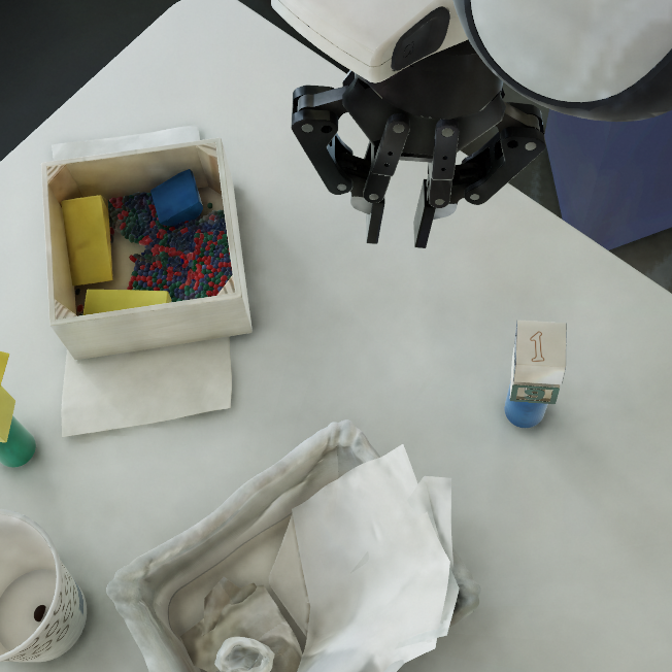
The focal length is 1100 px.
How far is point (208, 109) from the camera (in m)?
0.890
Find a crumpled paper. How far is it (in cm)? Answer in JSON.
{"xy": [242, 631], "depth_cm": 69.0}
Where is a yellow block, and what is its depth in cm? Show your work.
Pixel: (82, 227)
Endpoints: (83, 197), (94, 283)
Apparent span = sqrt((94 - 83)**2 + (283 - 197)**2) = 87 px
Physical span ~ 6.5 cm
Distance from the camera = focal length * physical span / apparent span = 1100 * 6.5 / 87 = 82.2 cm
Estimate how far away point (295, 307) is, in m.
0.818
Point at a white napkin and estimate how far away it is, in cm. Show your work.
Pixel: (185, 367)
Endpoints: (62, 394), (231, 378)
Apparent span = sqrt((231 - 62)**2 + (394 - 378)**2) = 170 px
Physical span ~ 12.2 cm
Distance from the camera = focal length * physical span / apparent span = 1100 * 12.2 / 170 = 78.9 cm
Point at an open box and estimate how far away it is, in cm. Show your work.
Pixel: (148, 248)
Endpoints: (127, 150), (154, 348)
Apparent span = sqrt((154 - 127)**2 + (348 - 150)**2) = 200 px
Physical span ~ 14.5 cm
Distance from the camera = focal length * physical span / apparent span = 1100 * 14.5 / 200 = 79.8 cm
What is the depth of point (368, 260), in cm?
83.2
